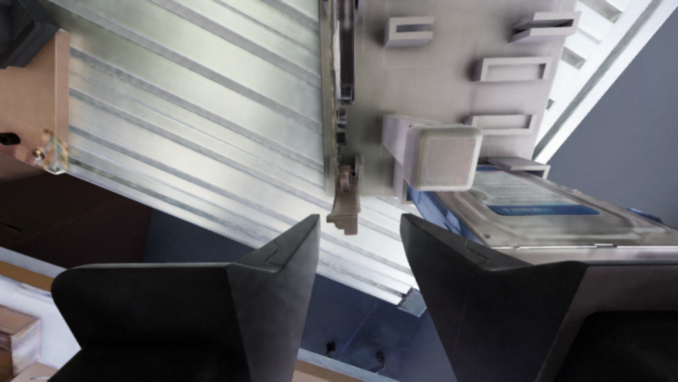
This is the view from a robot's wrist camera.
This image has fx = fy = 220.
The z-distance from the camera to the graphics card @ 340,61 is 14.1 cm.
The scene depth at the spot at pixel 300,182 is 26.4 cm.
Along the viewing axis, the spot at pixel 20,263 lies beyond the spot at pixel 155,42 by 25.9 cm.
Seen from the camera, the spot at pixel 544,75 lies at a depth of 19.8 cm.
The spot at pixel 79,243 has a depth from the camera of 88.2 cm.
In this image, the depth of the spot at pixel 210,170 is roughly 26.2 cm.
